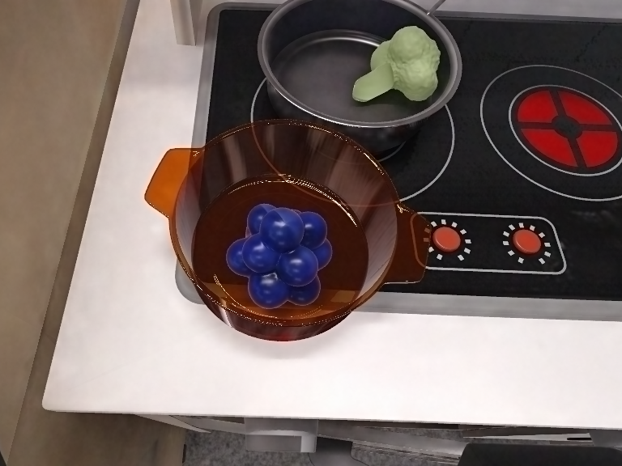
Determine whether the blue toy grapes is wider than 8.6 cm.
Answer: nope
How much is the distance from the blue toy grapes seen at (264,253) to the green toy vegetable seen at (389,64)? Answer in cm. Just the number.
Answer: 12.5
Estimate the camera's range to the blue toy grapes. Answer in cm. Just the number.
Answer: 16.0
